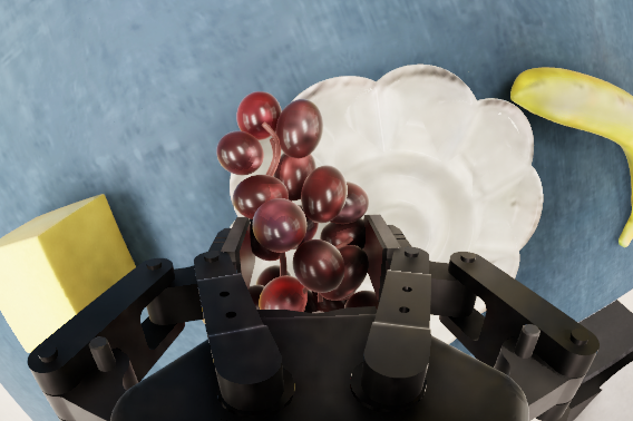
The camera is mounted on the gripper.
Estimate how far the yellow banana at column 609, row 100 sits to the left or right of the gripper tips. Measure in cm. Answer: 17.8 cm to the right to line up with the yellow banana.
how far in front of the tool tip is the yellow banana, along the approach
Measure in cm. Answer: Close to 1.7 cm.
